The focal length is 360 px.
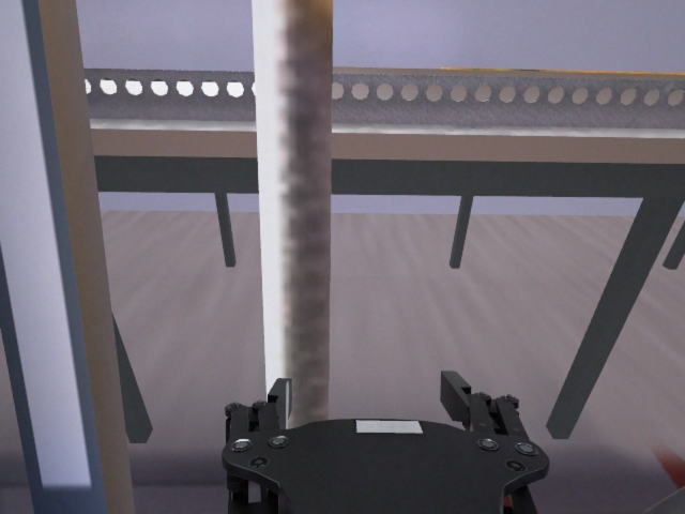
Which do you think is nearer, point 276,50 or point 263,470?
point 263,470

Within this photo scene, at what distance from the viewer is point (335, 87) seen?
1.624 feet

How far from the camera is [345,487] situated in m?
0.083

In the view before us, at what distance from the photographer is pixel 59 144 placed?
0.212 m

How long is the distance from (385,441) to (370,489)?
2.1 cm

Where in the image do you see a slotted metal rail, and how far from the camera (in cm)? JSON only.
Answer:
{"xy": [614, 111], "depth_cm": 28.6}

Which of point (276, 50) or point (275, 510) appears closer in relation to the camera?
point (275, 510)

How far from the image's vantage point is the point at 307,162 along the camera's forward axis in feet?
0.664

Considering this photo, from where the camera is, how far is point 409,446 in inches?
3.98

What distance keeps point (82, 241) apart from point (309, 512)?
23.5cm

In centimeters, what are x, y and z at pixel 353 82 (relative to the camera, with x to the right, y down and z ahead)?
(0.9, -13.4, 27.3)

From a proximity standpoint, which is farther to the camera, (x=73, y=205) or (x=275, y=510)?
(x=73, y=205)

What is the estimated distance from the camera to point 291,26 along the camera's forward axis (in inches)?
7.31

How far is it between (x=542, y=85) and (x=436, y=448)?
287mm

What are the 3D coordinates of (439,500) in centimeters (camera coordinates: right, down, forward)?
(2.2, 5.5, 8.0)

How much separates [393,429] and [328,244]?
0.124 meters

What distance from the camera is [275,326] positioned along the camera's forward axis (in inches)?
8.88

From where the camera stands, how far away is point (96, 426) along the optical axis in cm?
24.7
